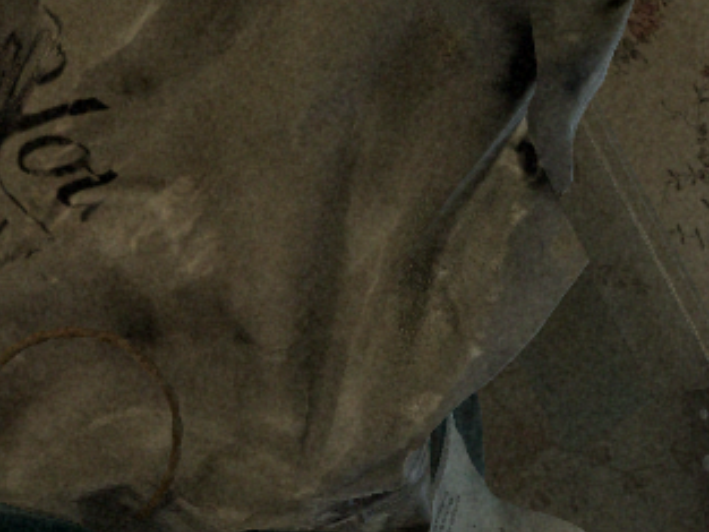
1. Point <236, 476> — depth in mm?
706
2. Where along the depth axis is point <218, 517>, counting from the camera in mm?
700
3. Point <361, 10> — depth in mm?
687
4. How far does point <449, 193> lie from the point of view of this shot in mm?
699
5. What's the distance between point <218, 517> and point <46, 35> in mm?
176
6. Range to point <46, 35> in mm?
720
